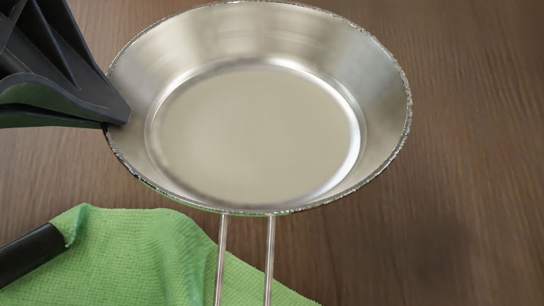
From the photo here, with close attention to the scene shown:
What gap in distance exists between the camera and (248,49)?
2.340 feet

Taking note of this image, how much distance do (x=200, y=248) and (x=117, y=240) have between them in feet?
0.137

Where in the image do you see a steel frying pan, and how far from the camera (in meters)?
(301, 73), 0.709 meters

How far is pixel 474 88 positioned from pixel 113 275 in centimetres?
23.2

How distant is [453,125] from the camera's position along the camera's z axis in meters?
0.793

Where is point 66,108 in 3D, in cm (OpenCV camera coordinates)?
(-8.6, -1.8, 62.8)

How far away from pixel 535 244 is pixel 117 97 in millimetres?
218

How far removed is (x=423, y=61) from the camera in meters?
0.831

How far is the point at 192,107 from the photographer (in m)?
0.692

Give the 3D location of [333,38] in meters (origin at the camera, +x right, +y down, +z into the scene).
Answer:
(0.029, -0.053, 0.704)

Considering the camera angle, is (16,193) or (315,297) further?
(16,193)

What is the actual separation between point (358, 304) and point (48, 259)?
0.482 ft

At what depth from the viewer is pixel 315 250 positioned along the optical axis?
726 mm

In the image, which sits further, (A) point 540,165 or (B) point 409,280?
(A) point 540,165

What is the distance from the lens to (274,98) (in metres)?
0.697

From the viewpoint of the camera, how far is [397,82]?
26.63 inches

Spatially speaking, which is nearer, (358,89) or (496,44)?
(358,89)

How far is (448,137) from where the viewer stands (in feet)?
2.578
